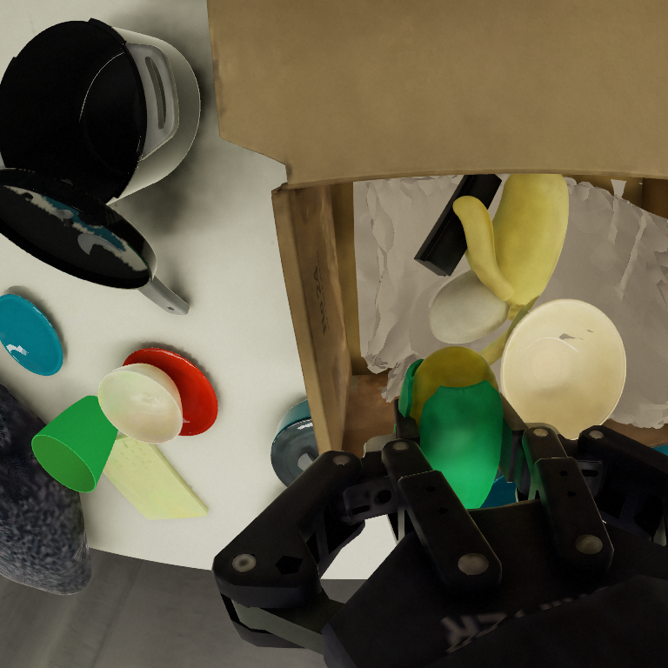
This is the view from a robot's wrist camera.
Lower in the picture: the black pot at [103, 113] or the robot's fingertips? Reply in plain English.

The robot's fingertips are lower in the picture.

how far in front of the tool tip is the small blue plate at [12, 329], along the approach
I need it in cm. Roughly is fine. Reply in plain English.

The approach depth from the fingertips to the small blue plate at [12, 329] is about 16 centimeters.

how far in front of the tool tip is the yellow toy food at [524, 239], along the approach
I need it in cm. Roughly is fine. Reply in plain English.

The approach depth from the fingertips to the yellow toy food at [524, 239] is about 5 centimeters.

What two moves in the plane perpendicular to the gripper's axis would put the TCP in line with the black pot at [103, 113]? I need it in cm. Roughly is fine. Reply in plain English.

In the gripper's own frame, pointing the fingers straight at the black pot at [103, 113] calls for a shift of 22 centimeters to the left and 17 centimeters up.

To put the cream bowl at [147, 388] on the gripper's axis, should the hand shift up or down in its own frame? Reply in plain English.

To aim directly at the cream bowl at [147, 388], the end effector must shift, in its own frame, down.

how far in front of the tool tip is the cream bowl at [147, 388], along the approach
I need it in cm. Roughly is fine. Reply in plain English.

The approach depth from the fingertips to the cream bowl at [147, 388] is about 16 centimeters.

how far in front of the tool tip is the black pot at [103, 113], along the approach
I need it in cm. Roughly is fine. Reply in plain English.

The approach depth from the fingertips to the black pot at [103, 113] is about 11 centimeters.

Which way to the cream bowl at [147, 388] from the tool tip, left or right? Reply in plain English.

The side of the gripper that the cream bowl at [147, 388] is on is the left.

